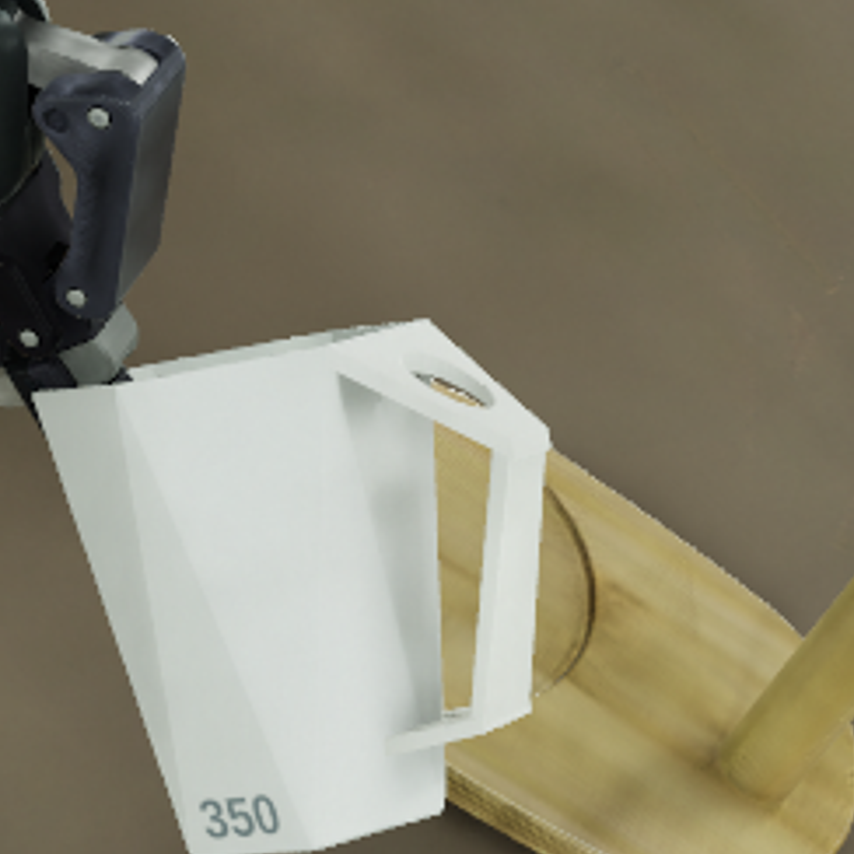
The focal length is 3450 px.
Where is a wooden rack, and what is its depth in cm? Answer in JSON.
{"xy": [736, 792], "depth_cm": 98.1}
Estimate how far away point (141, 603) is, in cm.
73.2
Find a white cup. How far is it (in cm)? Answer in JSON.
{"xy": [225, 600], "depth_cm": 72.2}
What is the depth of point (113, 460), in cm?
72.4
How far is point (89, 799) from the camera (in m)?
0.903
